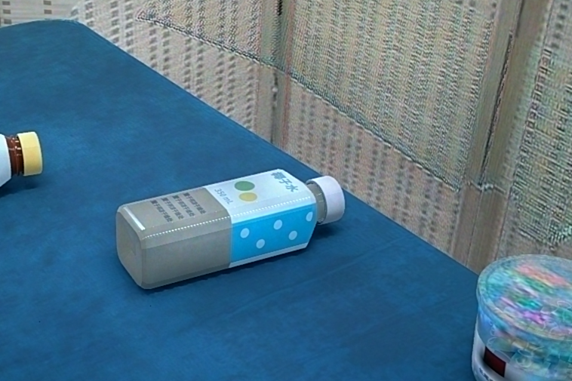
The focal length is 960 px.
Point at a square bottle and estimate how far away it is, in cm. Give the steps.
Position in the image: (176, 237)
Edges: (117, 251), (325, 203)
Apparent size = √((325 − 117)² + (251 − 203)²) = 213 px
True size ≈ 18.3 cm
Distance = focal length × true size / apparent size = 960 × 18.3 / 213 = 82.5 cm
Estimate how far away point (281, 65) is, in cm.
164.4
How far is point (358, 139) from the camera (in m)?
1.408
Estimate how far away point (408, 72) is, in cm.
123.5
